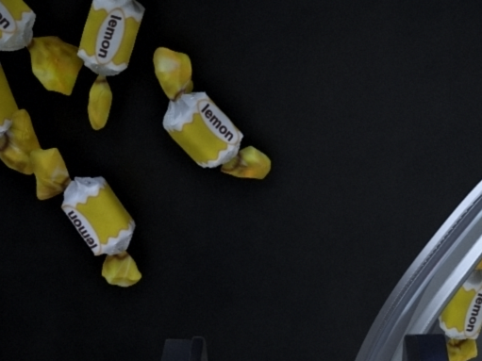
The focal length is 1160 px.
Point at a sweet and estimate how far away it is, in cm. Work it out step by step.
Location: (89, 213)
Opposite edges: (37, 147), (137, 268)
Size in pixels = √((137 - 37)² + (268 - 147)²) = 157 px
Real size ≈ 5.0 cm
Distance = focal length · real size / size in pixels = 1160 · 5.0 / 157 = 36.9 cm
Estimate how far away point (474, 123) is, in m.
0.37
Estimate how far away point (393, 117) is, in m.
0.36
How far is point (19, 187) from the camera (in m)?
0.37
